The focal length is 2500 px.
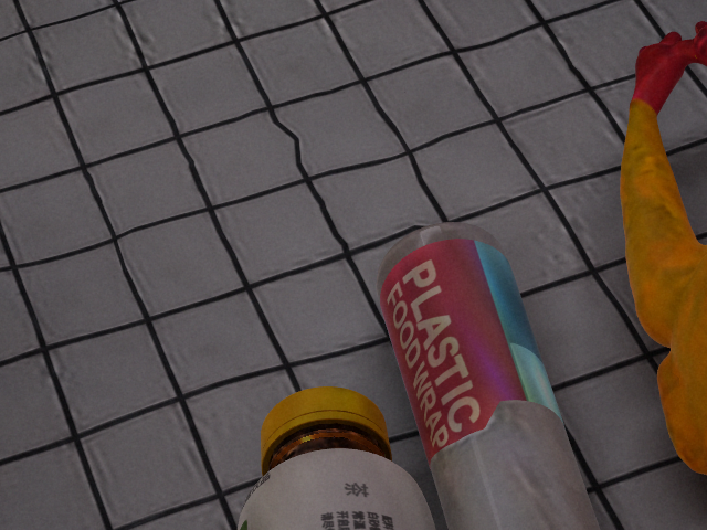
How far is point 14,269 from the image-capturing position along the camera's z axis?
3.044 ft

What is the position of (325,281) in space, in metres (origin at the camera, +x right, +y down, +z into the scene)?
(-0.010, 0.006, 0.904)

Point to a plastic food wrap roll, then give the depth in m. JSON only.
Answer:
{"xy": [421, 286], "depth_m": 0.831}

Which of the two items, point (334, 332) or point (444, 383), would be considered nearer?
point (444, 383)

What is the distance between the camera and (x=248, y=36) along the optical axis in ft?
3.336

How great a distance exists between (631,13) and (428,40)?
82 mm

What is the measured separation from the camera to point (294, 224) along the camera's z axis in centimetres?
92.9

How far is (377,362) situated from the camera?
870 mm

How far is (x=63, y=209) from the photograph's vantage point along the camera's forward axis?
953 mm

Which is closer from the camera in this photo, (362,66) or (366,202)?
(366,202)

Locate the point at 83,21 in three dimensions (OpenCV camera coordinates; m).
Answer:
(-0.112, -0.101, 1.038)

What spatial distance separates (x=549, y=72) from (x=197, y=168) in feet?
0.468

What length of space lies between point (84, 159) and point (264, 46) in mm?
91

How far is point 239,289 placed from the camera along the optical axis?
90.7 cm

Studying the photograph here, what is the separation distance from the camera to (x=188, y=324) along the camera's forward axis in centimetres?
89.7

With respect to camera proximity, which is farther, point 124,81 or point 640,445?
point 124,81

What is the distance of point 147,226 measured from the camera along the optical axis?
3.081 feet

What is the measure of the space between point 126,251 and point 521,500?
0.773 ft
